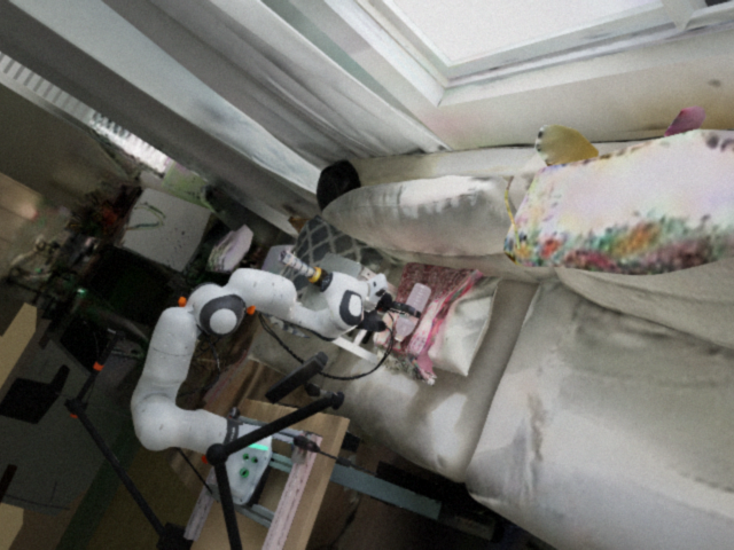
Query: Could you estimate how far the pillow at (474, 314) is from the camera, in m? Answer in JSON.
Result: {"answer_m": 1.72}
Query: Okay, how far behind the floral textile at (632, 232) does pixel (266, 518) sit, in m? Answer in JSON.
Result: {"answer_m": 0.47}
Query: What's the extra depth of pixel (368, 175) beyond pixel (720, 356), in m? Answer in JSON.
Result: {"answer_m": 1.03}
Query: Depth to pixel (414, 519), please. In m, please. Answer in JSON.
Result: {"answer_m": 2.26}
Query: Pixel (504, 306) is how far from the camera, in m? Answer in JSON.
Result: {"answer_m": 1.82}
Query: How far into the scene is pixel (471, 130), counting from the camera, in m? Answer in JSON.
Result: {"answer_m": 1.79}
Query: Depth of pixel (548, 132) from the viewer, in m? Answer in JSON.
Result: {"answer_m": 1.27}
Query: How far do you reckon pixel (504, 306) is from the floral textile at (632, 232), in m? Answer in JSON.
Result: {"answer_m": 0.76}
